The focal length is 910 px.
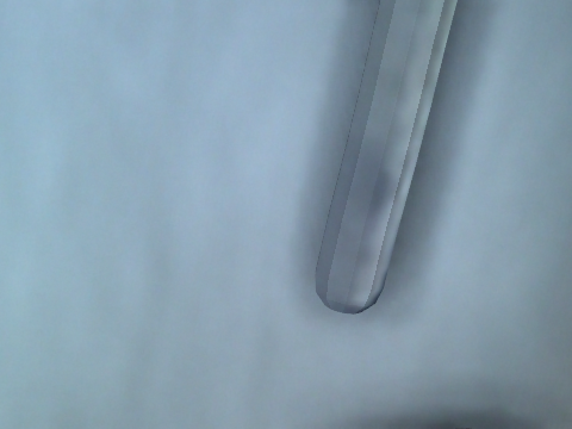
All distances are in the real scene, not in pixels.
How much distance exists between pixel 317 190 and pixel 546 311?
1.77 inches

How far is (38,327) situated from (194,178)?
0.143 feet

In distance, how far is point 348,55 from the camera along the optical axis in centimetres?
15.8

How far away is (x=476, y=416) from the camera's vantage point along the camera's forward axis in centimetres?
16.5

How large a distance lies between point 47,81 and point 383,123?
0.209 ft

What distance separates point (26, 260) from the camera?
17.4cm

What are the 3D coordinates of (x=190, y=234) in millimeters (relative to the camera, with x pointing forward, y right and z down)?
(168, -18, 4)

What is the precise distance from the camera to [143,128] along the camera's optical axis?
16.6 centimetres

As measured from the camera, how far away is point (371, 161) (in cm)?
14.8

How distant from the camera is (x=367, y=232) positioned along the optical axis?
15.0cm

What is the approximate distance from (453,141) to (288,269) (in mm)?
37

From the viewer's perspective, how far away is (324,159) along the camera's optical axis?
0.162m

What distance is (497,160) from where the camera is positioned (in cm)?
15.7

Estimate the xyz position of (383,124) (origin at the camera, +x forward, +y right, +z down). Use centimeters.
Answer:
(14.6, 1.5, -1.4)

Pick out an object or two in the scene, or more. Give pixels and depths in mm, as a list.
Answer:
- light grey cord (374, 159): 148 mm
